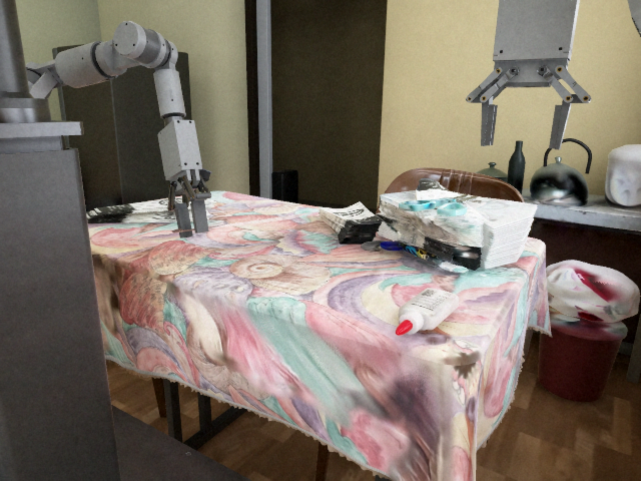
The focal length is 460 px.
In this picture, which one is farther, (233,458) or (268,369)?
(233,458)

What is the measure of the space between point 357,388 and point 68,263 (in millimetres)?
392

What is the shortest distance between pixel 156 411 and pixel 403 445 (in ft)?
4.22

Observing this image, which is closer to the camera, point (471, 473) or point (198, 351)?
point (471, 473)

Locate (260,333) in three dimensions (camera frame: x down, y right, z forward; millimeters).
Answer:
(144, -93, 711)

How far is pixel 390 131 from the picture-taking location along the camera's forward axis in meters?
2.65

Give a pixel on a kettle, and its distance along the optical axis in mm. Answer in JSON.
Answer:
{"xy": [554, 179], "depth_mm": 1874}

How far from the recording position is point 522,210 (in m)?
0.91

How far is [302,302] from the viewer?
71.1 centimetres

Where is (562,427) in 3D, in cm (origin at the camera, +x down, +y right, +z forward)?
(64.5, 83.6, 157.7)

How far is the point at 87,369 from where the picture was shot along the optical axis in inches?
22.36

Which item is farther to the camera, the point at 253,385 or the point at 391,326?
the point at 253,385

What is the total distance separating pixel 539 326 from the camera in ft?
3.59

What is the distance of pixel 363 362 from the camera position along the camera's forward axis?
0.61m

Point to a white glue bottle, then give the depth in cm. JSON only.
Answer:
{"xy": [433, 309], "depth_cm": 62.5}

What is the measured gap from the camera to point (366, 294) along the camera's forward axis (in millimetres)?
741

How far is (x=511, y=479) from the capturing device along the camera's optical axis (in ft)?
4.43

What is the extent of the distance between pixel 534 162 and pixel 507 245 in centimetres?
164.8

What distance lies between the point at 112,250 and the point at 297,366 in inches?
20.14
